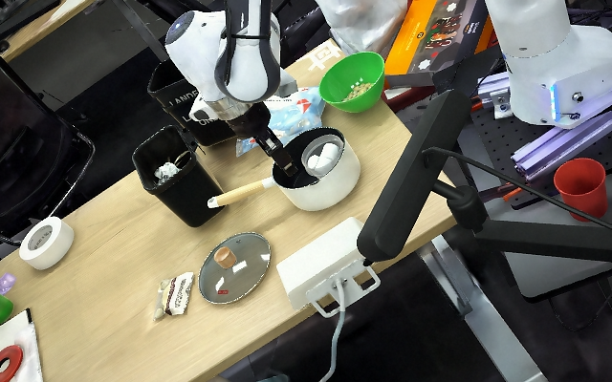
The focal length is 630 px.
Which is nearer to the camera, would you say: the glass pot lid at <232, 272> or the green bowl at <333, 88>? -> The nearer one is the glass pot lid.
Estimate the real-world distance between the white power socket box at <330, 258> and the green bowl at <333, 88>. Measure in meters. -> Around 0.50 m, point to point.
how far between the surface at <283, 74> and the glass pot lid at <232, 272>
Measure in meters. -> Close to 0.40 m.
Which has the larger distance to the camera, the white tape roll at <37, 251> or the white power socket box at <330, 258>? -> I think the white tape roll.
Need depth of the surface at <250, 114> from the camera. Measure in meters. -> Depth: 1.10 m.
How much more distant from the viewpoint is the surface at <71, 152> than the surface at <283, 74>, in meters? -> Looks like 1.65 m.
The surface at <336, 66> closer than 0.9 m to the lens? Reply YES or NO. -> NO.
